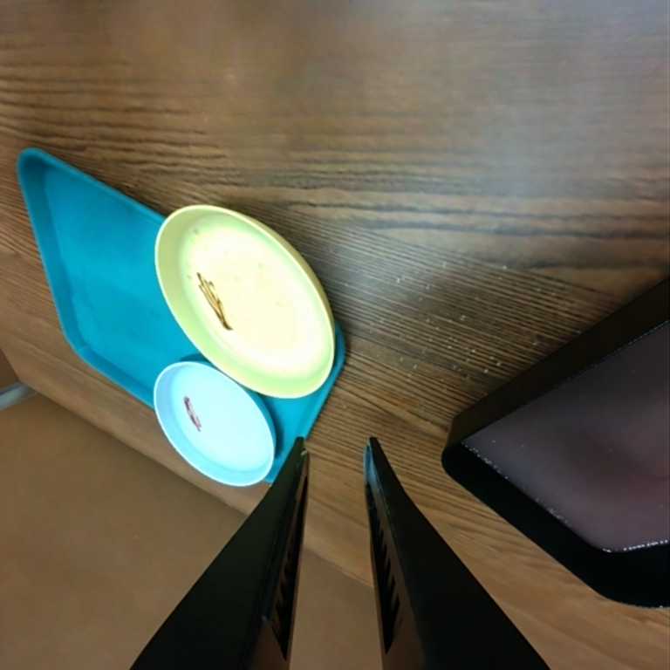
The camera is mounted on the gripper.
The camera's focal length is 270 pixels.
> the depth at the white plate at pixel (221,421), in cm? Leave out the unit.
36.4
> How far away from the viewer does the yellow plate at pixel (290,346) sit, in cm? Leave out the unit.
25.8
> The spot at pixel (401,115) is how far from the camera, in cm? Leave out the unit.
16.2
> Find which of the spot at pixel (61,598) and the spot at pixel (441,483) lies farther from the camera.
spot at pixel (61,598)
> Along the viewing direction, how far away is the spot at pixel (90,188), in cm? Leave out the unit.
28.2
> The spot at pixel (534,108) vs the spot at pixel (17,323): is the first one nearer the camera?
Yes
> How far into the scene is the spot at pixel (367,379), counting from the camera, in cm? Leave out the unit.
25.8
